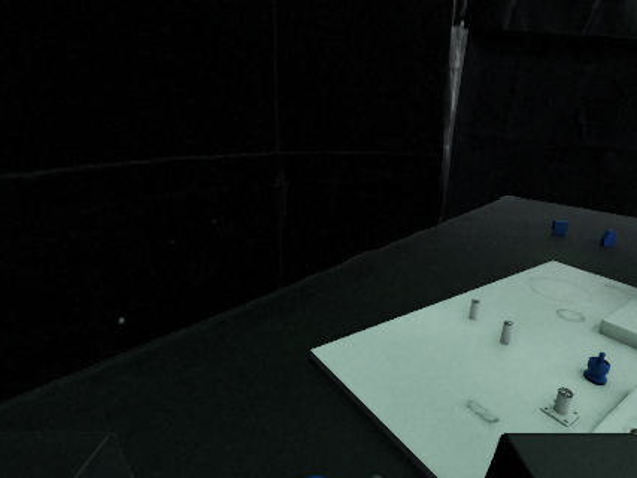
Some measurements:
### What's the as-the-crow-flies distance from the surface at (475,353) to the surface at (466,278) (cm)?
Approx. 16.7 cm.

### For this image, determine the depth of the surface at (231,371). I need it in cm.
Approx. 27.2 cm.

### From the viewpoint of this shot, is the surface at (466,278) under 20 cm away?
No.

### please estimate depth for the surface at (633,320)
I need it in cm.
Approx. 30.9 cm.

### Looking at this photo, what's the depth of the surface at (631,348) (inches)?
Approx. 11.5 in.

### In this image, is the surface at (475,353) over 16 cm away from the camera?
Yes.

